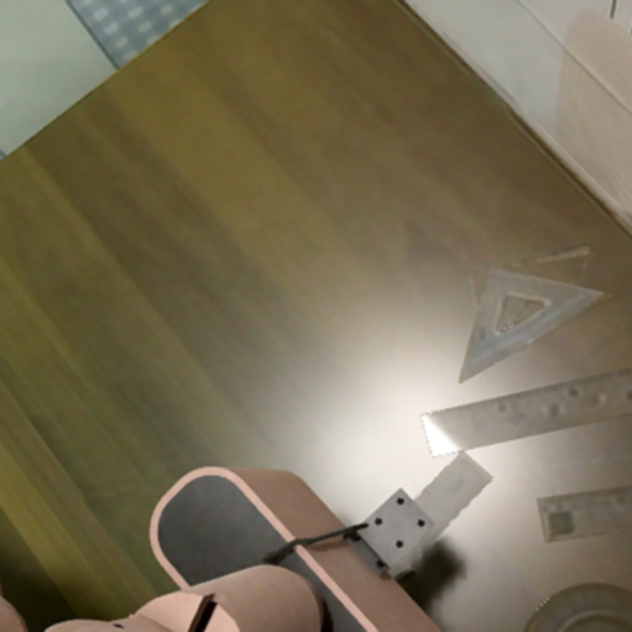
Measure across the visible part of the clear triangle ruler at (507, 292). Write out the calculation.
Real span ≈ 6.2 cm
Opposite edges: (492, 265), (535, 340)
Apparent span = √((535 - 492)² + (340 - 265)²) = 86 px
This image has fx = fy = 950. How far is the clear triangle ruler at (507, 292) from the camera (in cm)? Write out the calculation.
Distance = focal length × real span / apparent span = 950 × 6.2 / 86 = 68.5 cm
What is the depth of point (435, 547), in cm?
62.5
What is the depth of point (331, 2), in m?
0.73
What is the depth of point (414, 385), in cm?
65.4
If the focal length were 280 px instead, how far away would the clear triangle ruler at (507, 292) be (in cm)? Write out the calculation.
Distance = focal length × real span / apparent span = 280 × 6.2 / 86 = 20.2 cm
